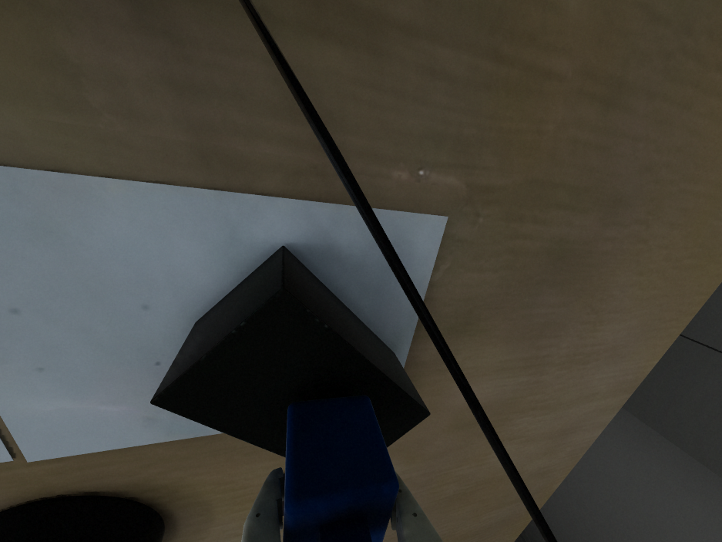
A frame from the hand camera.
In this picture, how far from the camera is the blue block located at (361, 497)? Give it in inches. 3.3
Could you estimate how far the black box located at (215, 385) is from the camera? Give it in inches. 4.2
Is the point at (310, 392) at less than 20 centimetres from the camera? Yes
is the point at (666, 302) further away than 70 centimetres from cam No
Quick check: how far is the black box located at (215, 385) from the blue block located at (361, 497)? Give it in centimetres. 7.9
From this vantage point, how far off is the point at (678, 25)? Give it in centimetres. 18.2
